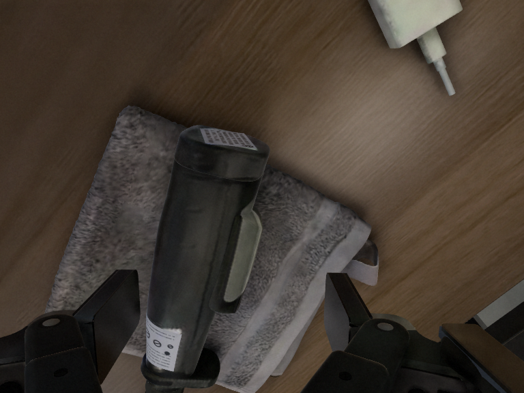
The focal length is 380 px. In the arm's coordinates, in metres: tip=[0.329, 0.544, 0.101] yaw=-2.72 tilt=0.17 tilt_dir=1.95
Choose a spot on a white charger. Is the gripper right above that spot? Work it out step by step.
White charger: pixel (396, 22)
Spot straight below the gripper: (242, 226)
Gap right in the image ≈ 0.083 m
Gap up in the image ≈ 0.102 m
Image right, in the arm's axes = (cos(yaw), sin(yaw)) = (cos(-2.72), sin(-2.72)) = (-0.912, -0.409)
Image up, in the arm's axes = (-sin(yaw), cos(yaw)) = (0.409, -0.912)
Move = gap right × image right + gap up × image up = 0.083 × (-0.912, -0.409) + 0.102 × (0.409, -0.912) = (-0.034, -0.127) m
Target = tip + move = (0.329, 0.544) + (-0.034, -0.127) = (0.295, 0.417) m
Distance to move = √((-0.034)² + (-0.127)²) = 0.131 m
Lined up (within 0.02 m)? 0.131 ≥ 0.02, so no
